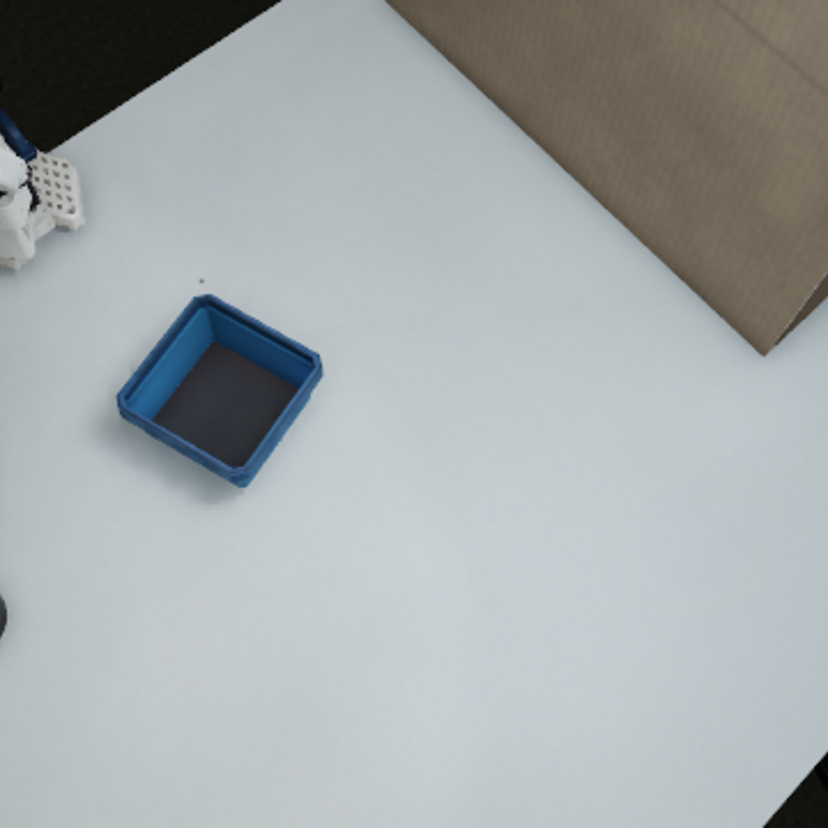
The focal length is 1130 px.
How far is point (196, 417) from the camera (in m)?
0.85
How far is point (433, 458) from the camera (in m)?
0.85
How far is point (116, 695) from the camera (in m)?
0.77
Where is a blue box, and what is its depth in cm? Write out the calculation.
Position in the image: (217, 357)
Edge pixels: (156, 343), (287, 430)
Size in pixels = sqrt((287 - 156)^2 + (430 - 343)^2) = 157 px
True size ≈ 11.6 cm
Depth = focal length * true size / size in pixels = 1130 * 11.6 / 157 = 83.5 cm
